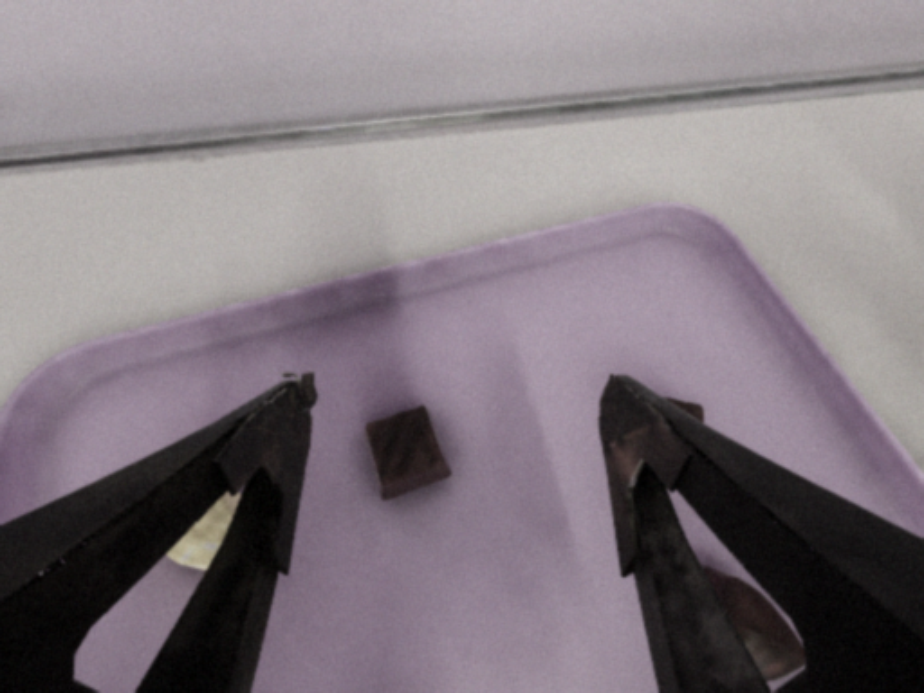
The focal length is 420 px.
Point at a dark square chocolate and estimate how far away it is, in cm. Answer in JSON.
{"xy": [415, 462], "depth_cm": 14.2}
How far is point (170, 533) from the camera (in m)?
0.06
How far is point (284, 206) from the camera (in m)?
0.21
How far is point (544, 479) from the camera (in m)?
0.16
